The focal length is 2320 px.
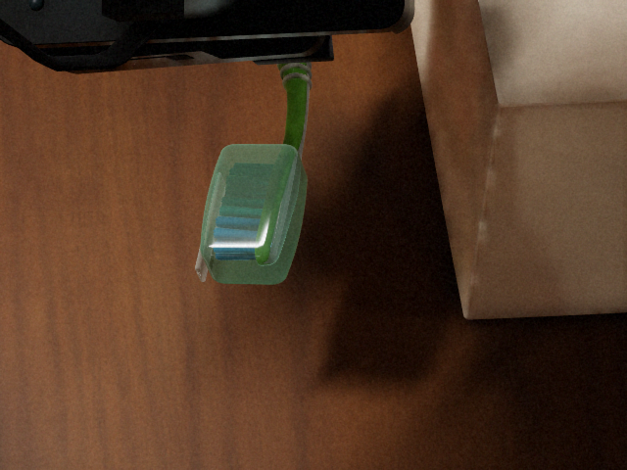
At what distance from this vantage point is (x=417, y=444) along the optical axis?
0.62 meters

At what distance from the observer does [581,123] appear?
1.909 ft

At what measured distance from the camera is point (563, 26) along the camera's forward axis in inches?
23.19

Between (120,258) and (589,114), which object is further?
(120,258)

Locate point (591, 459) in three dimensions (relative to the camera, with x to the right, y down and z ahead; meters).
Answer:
(0.074, 0.060, 0.621)

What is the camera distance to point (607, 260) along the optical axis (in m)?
0.63

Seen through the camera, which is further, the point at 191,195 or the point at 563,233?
the point at 191,195

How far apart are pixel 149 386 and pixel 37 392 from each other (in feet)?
0.10

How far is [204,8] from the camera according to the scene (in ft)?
1.76

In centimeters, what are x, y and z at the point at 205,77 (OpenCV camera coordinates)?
(-3.2, -4.7, 69.6)

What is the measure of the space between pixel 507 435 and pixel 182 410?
0.09 m

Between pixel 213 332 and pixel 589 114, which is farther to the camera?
pixel 213 332

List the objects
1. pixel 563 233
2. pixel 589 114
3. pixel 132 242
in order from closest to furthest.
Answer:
pixel 589 114
pixel 563 233
pixel 132 242

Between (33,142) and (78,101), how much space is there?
20 mm

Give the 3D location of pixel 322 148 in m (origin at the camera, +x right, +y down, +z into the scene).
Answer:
(0.003, -0.025, 0.681)

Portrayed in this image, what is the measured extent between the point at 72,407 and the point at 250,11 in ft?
0.45

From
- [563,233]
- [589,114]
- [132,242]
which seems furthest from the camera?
[132,242]

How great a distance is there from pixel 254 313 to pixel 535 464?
0.09 metres

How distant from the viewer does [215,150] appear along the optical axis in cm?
67.9

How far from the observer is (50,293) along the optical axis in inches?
25.42

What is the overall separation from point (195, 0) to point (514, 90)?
93 mm

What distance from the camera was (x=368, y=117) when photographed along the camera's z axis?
68.9 centimetres

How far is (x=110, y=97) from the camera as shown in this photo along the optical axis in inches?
27.15
